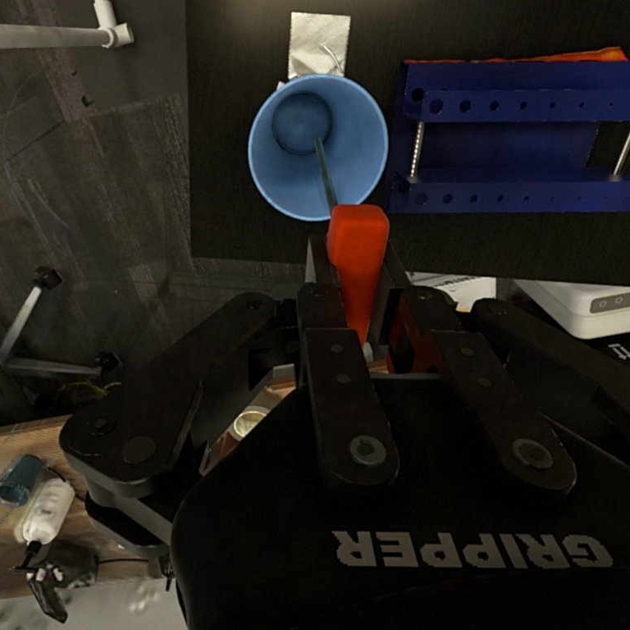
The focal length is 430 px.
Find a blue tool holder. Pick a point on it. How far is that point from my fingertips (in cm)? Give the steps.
Where the fingertips would meet: at (343, 265), depth ≈ 16.0 cm
Blue tool holder: at (478, 107), depth ≈ 31.7 cm
Ahead = object depth − fingertip depth = 31.7 − 16.0 = 15.7 cm
Right of the fingertips ≈ 12.6 cm
Down from the fingertips ≈ -13.4 cm
Distance = √(ahead² + right² + down²) = √(15.7² + 12.6² + (-13.4)²) = 24.2 cm
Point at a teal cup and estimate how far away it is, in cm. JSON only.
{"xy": [15, 489], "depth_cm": 98.7}
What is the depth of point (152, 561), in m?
1.233
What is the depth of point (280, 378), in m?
0.914
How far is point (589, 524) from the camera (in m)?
0.063
